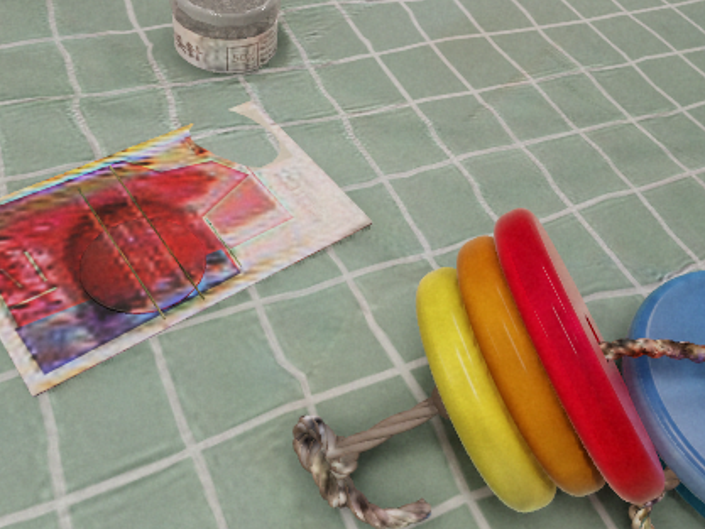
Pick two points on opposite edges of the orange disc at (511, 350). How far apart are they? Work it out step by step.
Real span ≈ 7.9 cm
Edge pixels: (463, 244), (579, 496)
Span in pixels = √((579 − 463)² + (496 − 244)²) = 277 px
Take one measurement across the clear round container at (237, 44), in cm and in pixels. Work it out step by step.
Real span ≈ 5.1 cm
Edge pixels: (174, 40), (277, 44)
Span in pixels = √((277 − 174)² + (44 − 40)²) = 103 px
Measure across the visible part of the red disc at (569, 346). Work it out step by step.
Real span ≈ 8.9 cm
Edge pixels: (503, 214), (647, 501)
Span in pixels = √((647 − 503)² + (501 − 214)²) = 321 px
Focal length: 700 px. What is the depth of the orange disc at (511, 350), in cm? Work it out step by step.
Depth = focal length × real span ÷ span in pixels = 700 × 7.9 ÷ 277 = 20.0 cm
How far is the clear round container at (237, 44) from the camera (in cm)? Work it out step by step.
Depth = focal length × real span ÷ span in pixels = 700 × 5.1 ÷ 103 = 34.7 cm
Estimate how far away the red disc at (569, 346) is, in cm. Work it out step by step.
Depth = focal length × real span ÷ span in pixels = 700 × 8.9 ÷ 321 = 19.4 cm
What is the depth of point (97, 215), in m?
0.278
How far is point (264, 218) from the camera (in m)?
0.294
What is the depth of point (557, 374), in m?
0.181
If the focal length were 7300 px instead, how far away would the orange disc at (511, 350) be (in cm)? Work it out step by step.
Depth = focal length × real span ÷ span in pixels = 7300 × 7.9 ÷ 277 = 208.2 cm
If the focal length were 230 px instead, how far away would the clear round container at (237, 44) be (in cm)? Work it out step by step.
Depth = focal length × real span ÷ span in pixels = 230 × 5.1 ÷ 103 = 11.4 cm
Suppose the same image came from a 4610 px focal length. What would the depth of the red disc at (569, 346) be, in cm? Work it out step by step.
Depth = focal length × real span ÷ span in pixels = 4610 × 8.9 ÷ 321 = 127.8 cm
